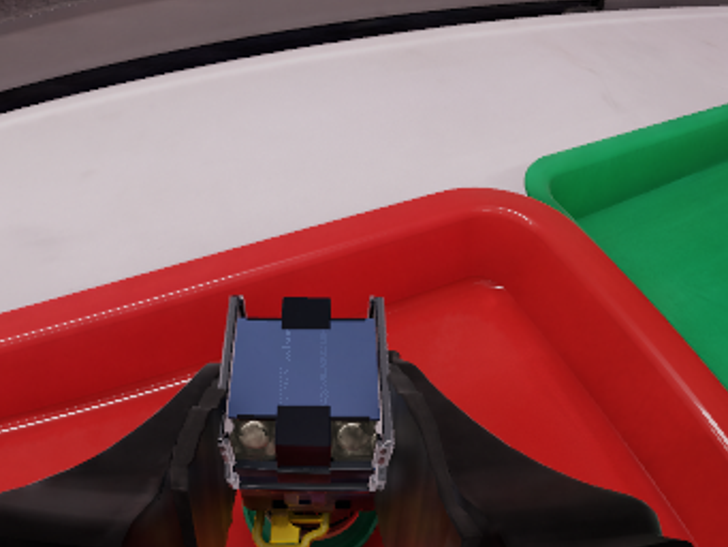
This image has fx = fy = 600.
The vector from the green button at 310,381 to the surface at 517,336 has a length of 5.0 inches.
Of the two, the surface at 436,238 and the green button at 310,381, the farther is the surface at 436,238.
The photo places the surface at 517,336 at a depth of 8.3 inches.
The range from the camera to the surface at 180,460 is 2.9 inches.
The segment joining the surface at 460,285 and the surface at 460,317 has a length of 0.5 inches.
